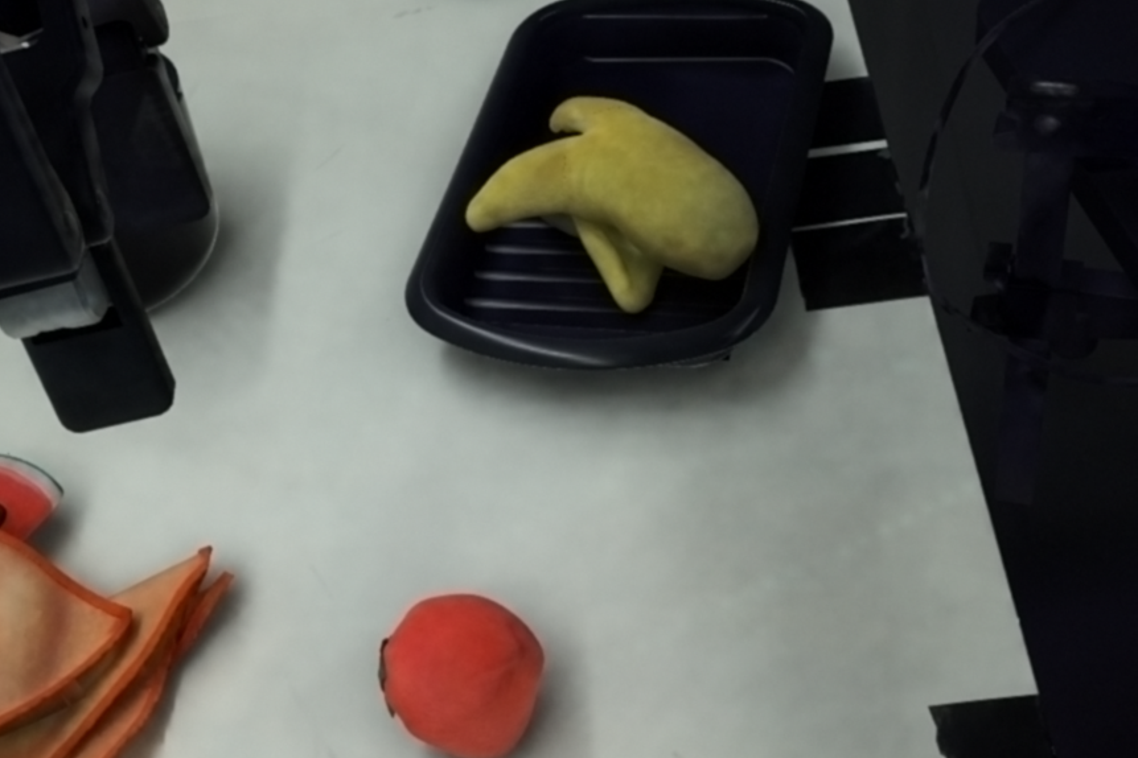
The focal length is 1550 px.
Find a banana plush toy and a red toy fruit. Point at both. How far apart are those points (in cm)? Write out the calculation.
Banana plush toy: at (637, 202), depth ~ 61.5 cm
Red toy fruit: at (457, 688), depth ~ 49.1 cm
Gap across the image ~ 18.5 cm
Depth gap = 61.5 - 49.1 = 12.4 cm
Total distance = sqrt(gap across the image**2 + depth gap**2) = sqrt(18.5**2 + 12.4**2) = 22.3 cm
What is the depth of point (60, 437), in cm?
67.5
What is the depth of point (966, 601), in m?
0.530
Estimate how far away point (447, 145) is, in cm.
76.1
